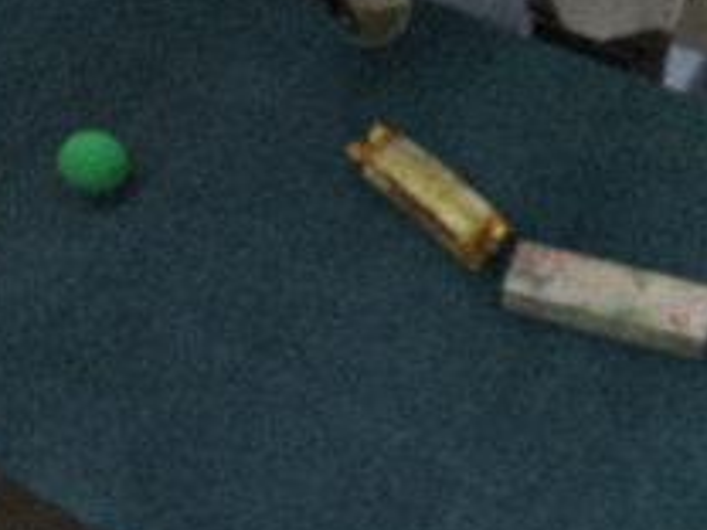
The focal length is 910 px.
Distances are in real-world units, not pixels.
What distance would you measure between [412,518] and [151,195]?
457mm

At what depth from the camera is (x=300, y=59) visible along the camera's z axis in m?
1.115

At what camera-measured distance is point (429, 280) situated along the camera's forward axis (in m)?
0.908

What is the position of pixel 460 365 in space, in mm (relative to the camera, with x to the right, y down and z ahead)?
(101, 94, 848)

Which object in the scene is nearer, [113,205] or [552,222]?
[552,222]

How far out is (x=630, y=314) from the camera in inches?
31.76

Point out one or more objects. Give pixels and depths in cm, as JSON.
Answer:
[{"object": "gold wrapped snack pack", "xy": [426, 178], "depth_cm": 94.5}, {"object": "green ball", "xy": [90, 171], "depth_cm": 98.4}, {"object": "glass jar", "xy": [389, 18], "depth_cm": 101.8}]

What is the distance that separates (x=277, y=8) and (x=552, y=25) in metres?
0.344

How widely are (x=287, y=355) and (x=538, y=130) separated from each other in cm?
37.5

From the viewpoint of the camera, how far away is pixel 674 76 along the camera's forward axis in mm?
1623

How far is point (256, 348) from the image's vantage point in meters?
0.891

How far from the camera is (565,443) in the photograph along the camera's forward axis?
78.6 centimetres

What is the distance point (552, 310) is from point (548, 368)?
55mm

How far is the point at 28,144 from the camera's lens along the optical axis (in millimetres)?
1085

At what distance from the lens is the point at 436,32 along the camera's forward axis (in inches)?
43.96

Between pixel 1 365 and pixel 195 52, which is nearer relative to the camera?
pixel 1 365

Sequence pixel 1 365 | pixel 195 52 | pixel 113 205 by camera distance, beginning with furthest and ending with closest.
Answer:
pixel 195 52 > pixel 113 205 > pixel 1 365

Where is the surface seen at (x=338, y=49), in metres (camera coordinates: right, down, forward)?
(-0.014, -0.260, 1.119)
